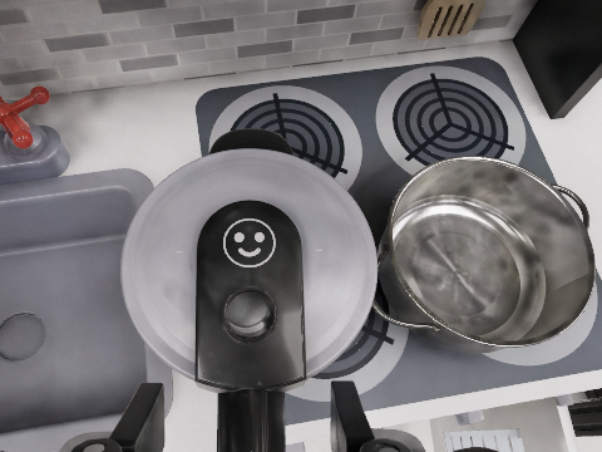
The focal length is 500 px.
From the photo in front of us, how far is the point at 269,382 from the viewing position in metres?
0.218

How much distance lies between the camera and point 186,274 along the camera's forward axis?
0.779 ft

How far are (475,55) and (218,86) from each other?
0.220 m

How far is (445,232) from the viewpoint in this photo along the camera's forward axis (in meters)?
0.364

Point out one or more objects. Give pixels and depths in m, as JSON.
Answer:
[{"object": "grey cookware", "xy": [270, 237], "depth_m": 0.237}, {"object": "silver metal pot", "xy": [469, 279], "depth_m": 0.350}]

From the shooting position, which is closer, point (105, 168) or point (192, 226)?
point (192, 226)

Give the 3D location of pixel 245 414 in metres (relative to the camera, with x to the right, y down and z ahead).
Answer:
(-0.024, 0.081, 0.213)

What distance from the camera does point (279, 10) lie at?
35.9cm

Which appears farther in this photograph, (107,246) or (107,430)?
(107,246)

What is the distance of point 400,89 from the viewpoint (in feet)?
1.361

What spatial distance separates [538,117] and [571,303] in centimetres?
17.6

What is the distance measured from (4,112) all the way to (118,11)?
0.101 metres

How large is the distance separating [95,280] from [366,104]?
0.865ft

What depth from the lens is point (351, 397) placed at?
14.5cm

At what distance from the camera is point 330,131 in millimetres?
393

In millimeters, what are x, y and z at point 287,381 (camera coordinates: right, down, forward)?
(-6, 68, 220)

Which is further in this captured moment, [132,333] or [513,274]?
[132,333]

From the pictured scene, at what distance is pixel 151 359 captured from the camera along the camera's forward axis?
30.8 cm
